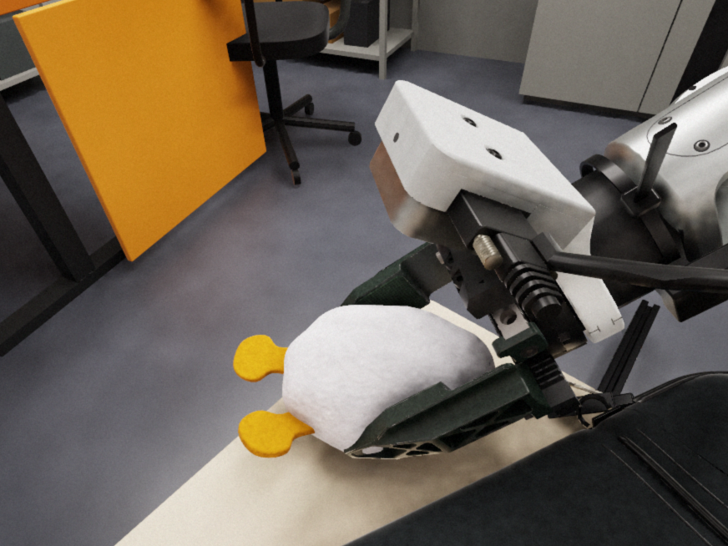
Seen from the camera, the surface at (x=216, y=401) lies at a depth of 1.1 meters.
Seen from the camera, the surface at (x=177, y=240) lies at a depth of 1.6 meters.
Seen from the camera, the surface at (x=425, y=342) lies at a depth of 0.2 meters.
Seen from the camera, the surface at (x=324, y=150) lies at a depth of 2.0 meters.
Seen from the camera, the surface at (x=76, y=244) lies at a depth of 1.3 meters.
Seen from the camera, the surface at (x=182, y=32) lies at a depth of 1.3 meters.
